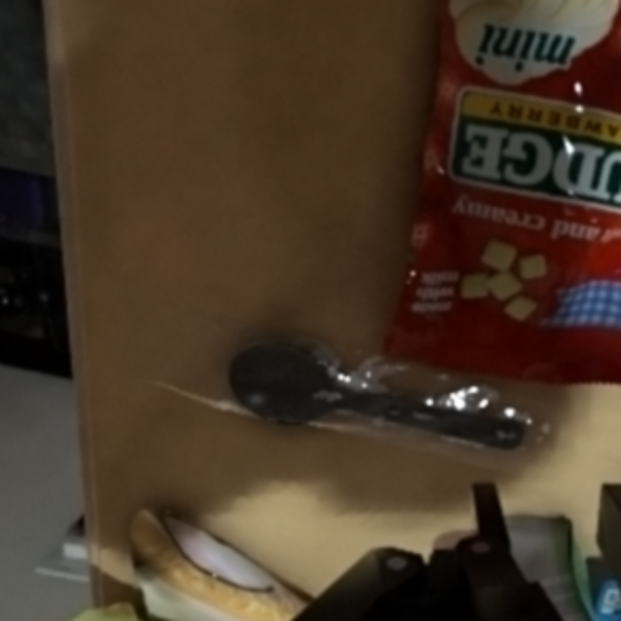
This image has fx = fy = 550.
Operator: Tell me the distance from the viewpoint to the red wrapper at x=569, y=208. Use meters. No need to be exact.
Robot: 0.17
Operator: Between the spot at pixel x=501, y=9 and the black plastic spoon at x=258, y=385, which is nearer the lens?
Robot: spot at pixel x=501, y=9
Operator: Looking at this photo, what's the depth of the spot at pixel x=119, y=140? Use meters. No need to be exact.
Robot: 0.23
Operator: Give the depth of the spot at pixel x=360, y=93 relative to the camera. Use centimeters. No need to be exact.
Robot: 21
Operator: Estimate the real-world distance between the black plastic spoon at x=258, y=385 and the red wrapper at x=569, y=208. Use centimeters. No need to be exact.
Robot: 14
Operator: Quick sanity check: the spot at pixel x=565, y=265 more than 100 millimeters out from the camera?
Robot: yes
